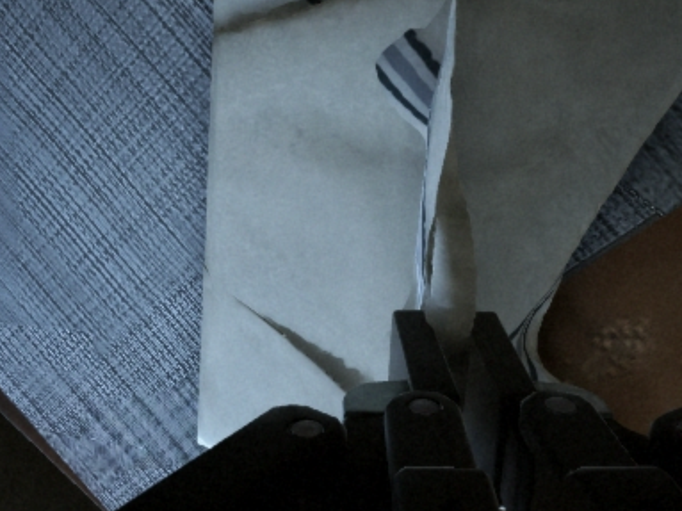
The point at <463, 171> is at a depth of 9 inches.
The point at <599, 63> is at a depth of 8 inches.
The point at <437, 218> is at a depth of 6 inches.
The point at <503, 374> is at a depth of 6 inches.
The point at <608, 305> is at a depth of 10 inches.
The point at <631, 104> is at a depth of 8 inches.
